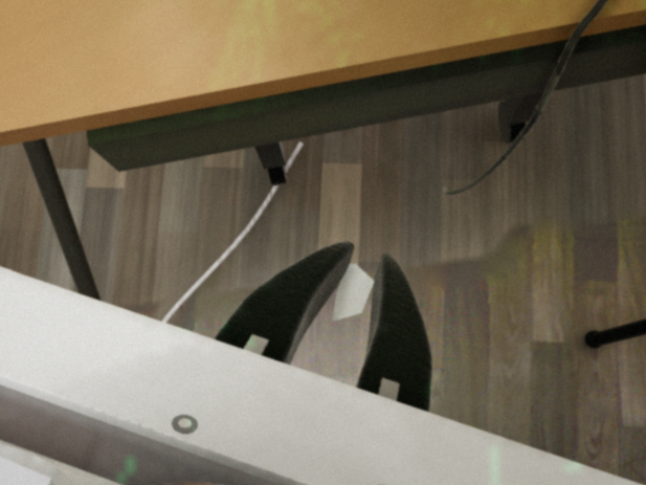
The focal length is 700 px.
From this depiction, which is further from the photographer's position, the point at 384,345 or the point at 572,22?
the point at 572,22

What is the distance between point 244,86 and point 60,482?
28.3 centimetres

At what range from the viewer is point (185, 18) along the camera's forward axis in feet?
1.25

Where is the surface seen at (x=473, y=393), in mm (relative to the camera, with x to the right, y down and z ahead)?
(234, 234, 1084)

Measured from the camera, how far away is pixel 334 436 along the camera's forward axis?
0.509ft

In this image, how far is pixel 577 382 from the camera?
1080mm

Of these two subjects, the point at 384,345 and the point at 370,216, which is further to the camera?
the point at 370,216

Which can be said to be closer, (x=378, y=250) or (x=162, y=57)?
(x=162, y=57)

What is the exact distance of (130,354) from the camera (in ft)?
0.54

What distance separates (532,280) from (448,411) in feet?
0.81

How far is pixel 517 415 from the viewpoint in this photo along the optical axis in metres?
1.07

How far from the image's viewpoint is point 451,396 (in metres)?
1.08

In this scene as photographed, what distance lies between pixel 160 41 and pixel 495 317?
84.3 centimetres

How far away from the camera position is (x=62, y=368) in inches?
6.05

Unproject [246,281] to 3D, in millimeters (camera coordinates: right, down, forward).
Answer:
(-125, 63, 1137)

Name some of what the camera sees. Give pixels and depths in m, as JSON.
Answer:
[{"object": "white paper scrap", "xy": [355, 276], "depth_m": 0.275}]

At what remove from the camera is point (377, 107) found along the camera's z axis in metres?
0.41

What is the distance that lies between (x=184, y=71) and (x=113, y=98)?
1.62 inches
